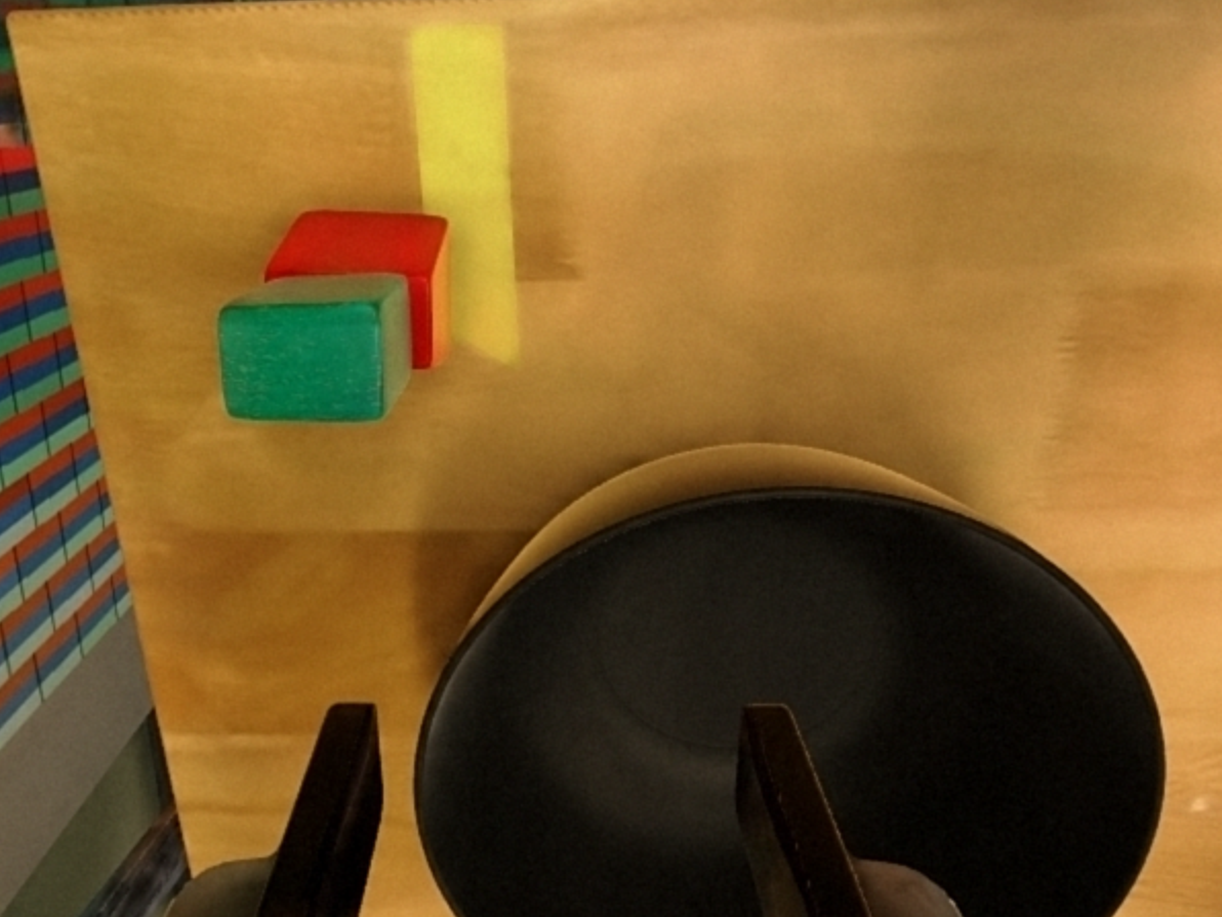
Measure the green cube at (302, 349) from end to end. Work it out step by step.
Real size: about 4.3 cm
Edges: (219, 352), (411, 346)
Apparent size = sqrt((411 - 219)^2 + (352 - 346)^2) = 192 px
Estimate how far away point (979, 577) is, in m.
0.231
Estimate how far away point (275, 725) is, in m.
0.284
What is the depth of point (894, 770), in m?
0.261
